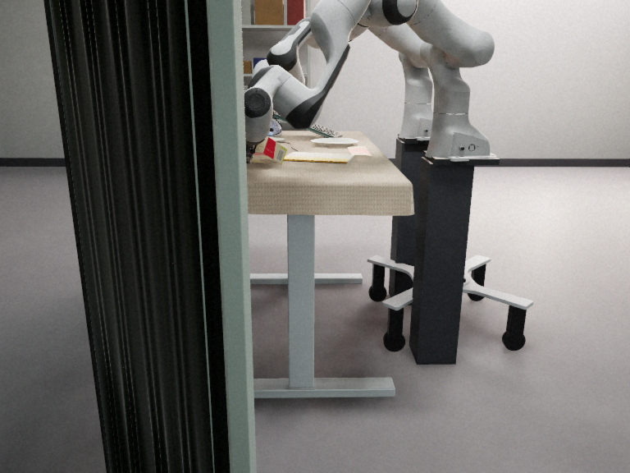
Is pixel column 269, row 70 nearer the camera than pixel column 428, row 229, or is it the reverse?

Pixel column 269, row 70

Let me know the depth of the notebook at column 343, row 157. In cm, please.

Approx. 176 cm

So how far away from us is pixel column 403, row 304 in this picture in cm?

Approx. 193 cm

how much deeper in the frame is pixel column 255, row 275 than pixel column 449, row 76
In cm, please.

Approx. 96 cm

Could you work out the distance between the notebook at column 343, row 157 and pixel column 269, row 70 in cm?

Approx. 51 cm

